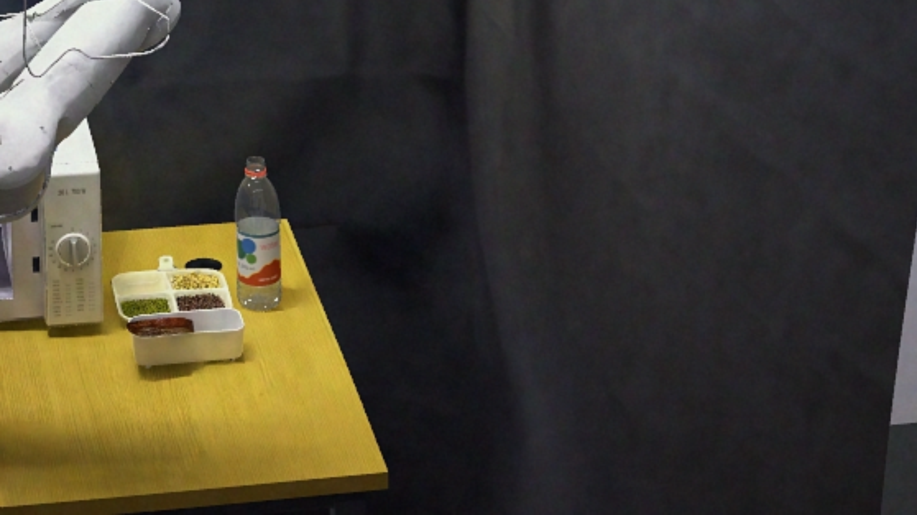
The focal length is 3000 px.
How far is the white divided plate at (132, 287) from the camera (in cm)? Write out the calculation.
Real size ~ 16.4 cm
Edges: (113, 294), (224, 278)
Apparent size = sqrt((224 - 113)**2 + (294 - 278)**2) = 112 px
Distance from the camera = focal length * real size / apparent size = 3000 * 16.4 / 112 = 439.3 cm
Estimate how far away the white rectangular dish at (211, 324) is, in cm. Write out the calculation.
Real size ~ 15.3 cm
Edges: (131, 342), (243, 332)
Apparent size = sqrt((243 - 131)**2 + (342 - 332)**2) = 112 px
Distance from the camera = focal length * real size / apparent size = 3000 * 15.3 / 112 = 409.8 cm
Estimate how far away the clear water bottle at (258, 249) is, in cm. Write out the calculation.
Real size ~ 22.3 cm
Edges: (258, 156), (258, 310)
Apparent size = 310 - 156 = 154 px
Distance from the camera = focal length * real size / apparent size = 3000 * 22.3 / 154 = 434.4 cm
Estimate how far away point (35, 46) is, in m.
3.672
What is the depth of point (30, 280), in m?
4.198
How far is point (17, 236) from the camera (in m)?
4.167
